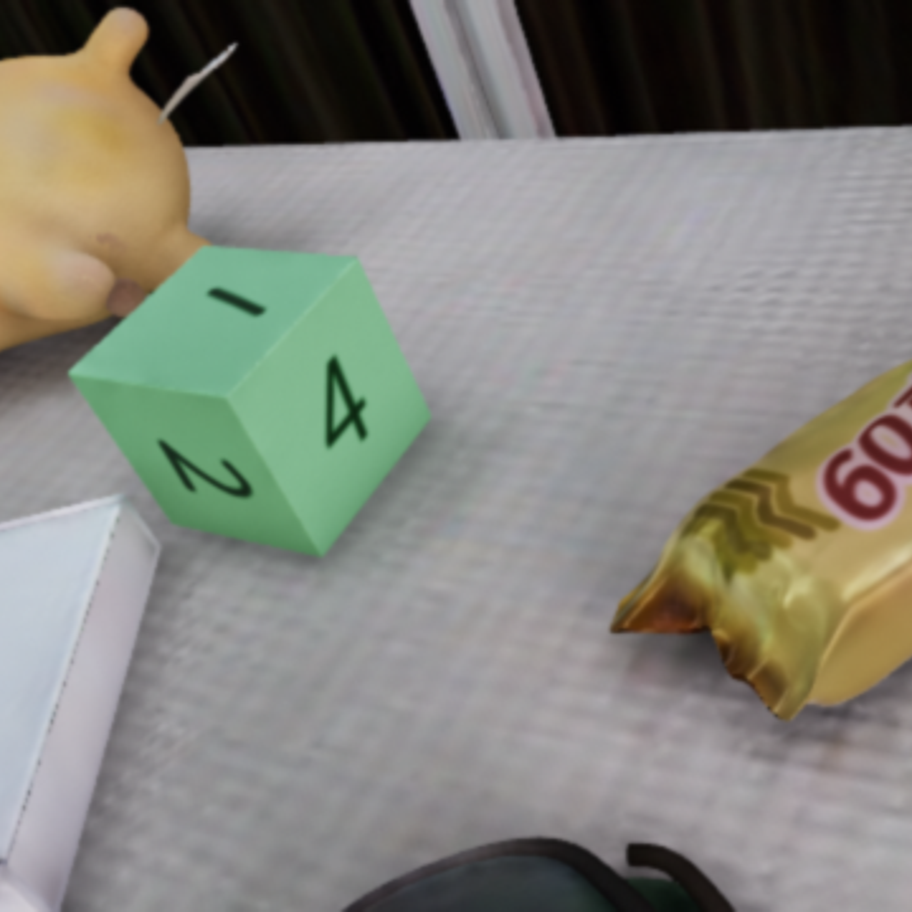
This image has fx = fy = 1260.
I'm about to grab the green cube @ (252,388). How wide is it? about 10 cm
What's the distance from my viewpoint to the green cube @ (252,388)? about 35 cm
